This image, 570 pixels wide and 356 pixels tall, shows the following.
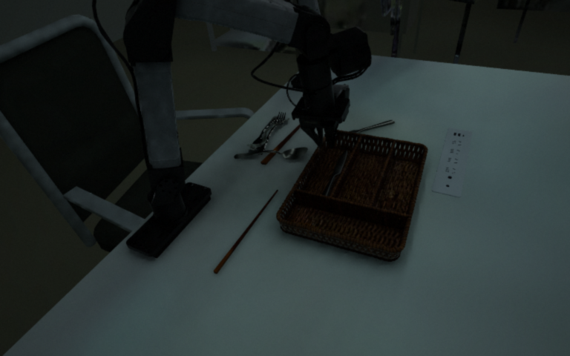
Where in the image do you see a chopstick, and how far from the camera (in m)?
(217, 271), 0.666 m

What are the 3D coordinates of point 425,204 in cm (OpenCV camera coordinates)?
(29.4, 5.5, 76.4)

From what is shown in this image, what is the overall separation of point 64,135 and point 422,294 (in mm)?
1047

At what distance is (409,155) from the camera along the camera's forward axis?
89.6cm

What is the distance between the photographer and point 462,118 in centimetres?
100.4

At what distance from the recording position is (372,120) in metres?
1.031

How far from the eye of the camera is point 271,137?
100.3cm

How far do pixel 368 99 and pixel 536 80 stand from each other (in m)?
0.527

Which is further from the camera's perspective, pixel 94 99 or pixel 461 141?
pixel 94 99

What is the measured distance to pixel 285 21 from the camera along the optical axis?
560mm

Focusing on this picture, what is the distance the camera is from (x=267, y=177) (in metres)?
0.871

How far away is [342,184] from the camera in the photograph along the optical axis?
31.95 inches

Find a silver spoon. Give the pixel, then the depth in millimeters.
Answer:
[294,152], 931 millimeters

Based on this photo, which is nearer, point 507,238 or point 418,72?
point 507,238

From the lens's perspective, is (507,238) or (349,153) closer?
(507,238)

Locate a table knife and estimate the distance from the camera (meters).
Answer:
(336, 170), 0.858 meters

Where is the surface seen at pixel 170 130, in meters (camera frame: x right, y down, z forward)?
(-0.196, -0.081, 0.625)

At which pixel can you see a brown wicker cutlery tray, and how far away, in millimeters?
(359, 199), 783 millimeters

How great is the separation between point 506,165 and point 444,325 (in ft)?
1.505

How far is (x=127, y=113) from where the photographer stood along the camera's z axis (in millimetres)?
1306

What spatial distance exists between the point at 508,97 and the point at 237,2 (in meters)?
0.903
